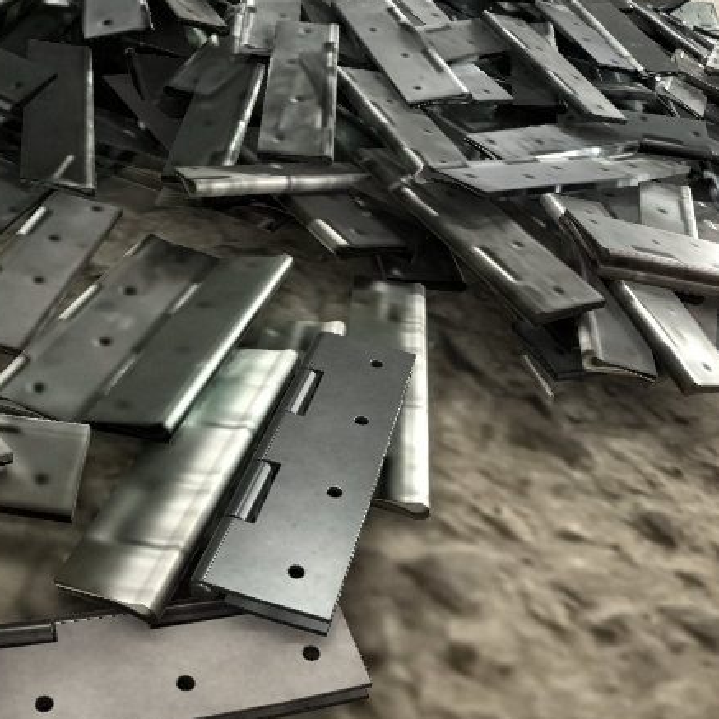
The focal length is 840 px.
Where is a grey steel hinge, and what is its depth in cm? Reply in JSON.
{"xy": [305, 565], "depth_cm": 21.2}
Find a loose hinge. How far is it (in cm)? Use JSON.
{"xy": [132, 563], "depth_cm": 20.9}
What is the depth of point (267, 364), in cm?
28.5
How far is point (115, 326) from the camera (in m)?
0.30
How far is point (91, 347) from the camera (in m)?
0.29
